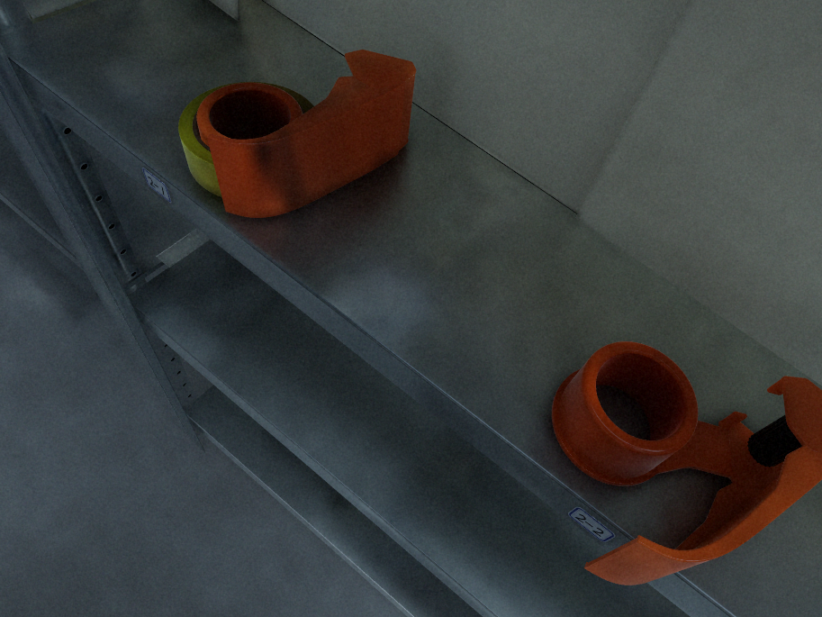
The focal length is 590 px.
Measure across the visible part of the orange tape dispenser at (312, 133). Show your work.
Actual span ≈ 15.4 cm
Opposite edges: (213, 161), (411, 107)
Span in pixels = √((411 − 213)² + (161 − 107)²) = 205 px
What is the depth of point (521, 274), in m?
0.443
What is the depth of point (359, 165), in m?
0.454
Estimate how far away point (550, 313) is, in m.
0.428
